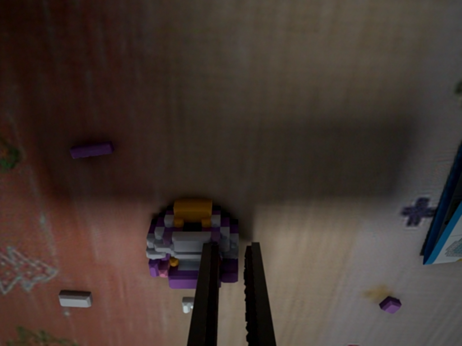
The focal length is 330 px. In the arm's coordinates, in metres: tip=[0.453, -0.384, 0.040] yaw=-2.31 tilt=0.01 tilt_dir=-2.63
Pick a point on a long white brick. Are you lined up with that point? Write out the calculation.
Long white brick: at (86, 296)
Spot straight below the gripper: (231, 254)
Error right in the picture ≈ -0.078 m
Error up in the picture ≈ -0.044 m
Picture right, in the arm's axes = (cos(yaw), sin(yaw)) = (cos(-2.31), sin(-2.31)) = (-0.674, -0.739)
Picture up, in the arm's axes = (-sin(yaw), cos(yaw)) = (0.739, -0.674)
Move = error right · picture right + error up · picture up = -0.078 · (-0.674, -0.739) + (-0.044) · (0.739, -0.674) = (0.020, 0.087) m
New position = tip + move = (0.453, -0.384) + (0.020, 0.087) = (0.473, -0.297) m
Length of the move = √(0.020² + 0.087²) = 0.089 m
Lined up (within 0.02 m)? 0.089 ≥ 0.02, so no
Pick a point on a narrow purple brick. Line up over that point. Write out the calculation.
Narrow purple brick: at (80, 150)
Spot straight below the gripper: (231, 254)
Error right in the picture ≈ -0.059 m
Error up in the picture ≈ 0.047 m
Picture right, in the arm's axes = (cos(yaw), sin(yaw)) = (cos(-2.31), sin(-2.31)) = (-0.674, -0.739)
Picture up, in the arm's axes = (-sin(yaw), cos(yaw)) = (0.739, -0.674)
Move = error right · picture right + error up · picture up = -0.059 · (-0.674, -0.739) + 0.047 · (0.739, -0.674) = (0.074, 0.012) m
New position = tip + move = (0.453, -0.384) + (0.074, 0.012) = (0.527, -0.372) m
Length of the move = √(0.074² + 0.012²) = 0.075 m
Lined up to begin with (within 0.02 m)? 0.075 ≥ 0.02, so no
